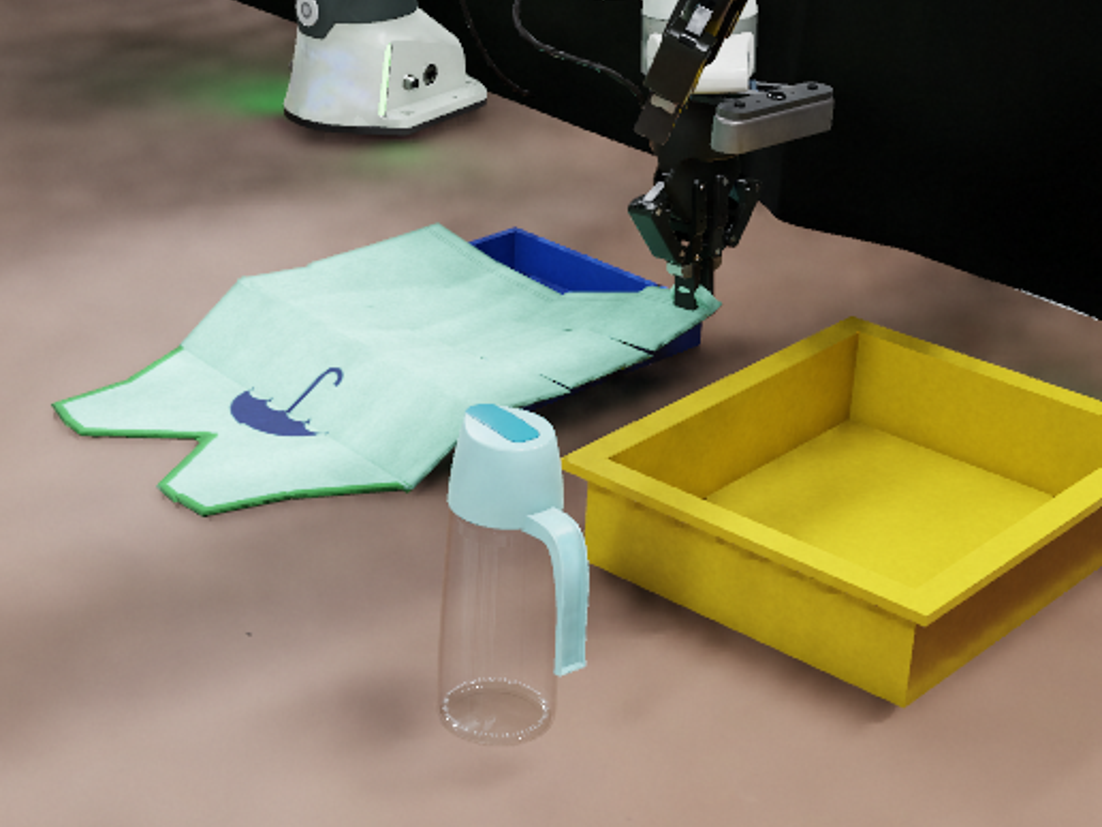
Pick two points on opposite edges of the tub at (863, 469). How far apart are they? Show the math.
Physical span ≈ 32.5 cm
Edges: (626, 425), (1080, 581)
Span in pixels = √((1080 − 626)² + (581 − 425)²) = 480 px
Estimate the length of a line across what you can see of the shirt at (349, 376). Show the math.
Physical span ≈ 46.1 cm
Edges: (130, 437), (674, 288)
Span in pixels = √((674 − 130)² + (437 − 288)²) = 564 px
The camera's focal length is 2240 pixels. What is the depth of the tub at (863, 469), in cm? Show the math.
Depth = focal length × physical span / span in pixels = 2240 × 32.5 / 480 = 151.7 cm
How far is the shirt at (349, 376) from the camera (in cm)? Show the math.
Depth = focal length × physical span / span in pixels = 2240 × 46.1 / 564 = 183.1 cm
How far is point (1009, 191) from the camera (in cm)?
199.7
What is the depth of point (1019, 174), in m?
1.985
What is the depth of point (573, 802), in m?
1.294
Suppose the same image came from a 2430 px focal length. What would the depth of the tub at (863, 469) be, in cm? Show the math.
Depth = focal length × physical span / span in pixels = 2430 × 32.5 / 480 = 164.5 cm
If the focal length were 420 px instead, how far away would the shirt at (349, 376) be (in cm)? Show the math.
Depth = focal length × physical span / span in pixels = 420 × 46.1 / 564 = 34.3 cm
